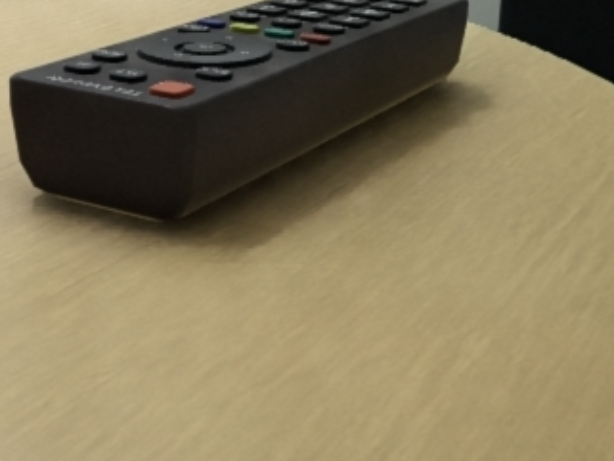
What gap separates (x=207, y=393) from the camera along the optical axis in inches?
7.66

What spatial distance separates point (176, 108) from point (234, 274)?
1.38 inches

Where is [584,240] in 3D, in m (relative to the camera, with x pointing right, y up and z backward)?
(0.057, -0.002, -0.262)

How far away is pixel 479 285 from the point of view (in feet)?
0.780

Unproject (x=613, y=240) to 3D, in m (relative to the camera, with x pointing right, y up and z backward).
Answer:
(0.063, -0.002, -0.263)

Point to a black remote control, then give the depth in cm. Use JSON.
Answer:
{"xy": [169, 115], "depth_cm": 24.5}

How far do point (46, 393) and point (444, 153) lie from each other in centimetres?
14.9

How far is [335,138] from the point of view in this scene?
32.2 centimetres

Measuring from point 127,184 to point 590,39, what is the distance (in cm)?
63.6

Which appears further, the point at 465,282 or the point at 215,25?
the point at 215,25

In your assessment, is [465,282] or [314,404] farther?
[465,282]

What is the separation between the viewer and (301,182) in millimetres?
289

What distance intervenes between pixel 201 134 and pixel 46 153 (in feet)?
0.122

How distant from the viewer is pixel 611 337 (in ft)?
0.720

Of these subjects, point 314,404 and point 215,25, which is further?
point 215,25

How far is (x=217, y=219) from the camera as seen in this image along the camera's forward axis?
26.5 cm

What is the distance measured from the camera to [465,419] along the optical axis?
0.191 metres

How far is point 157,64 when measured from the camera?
27.7 cm
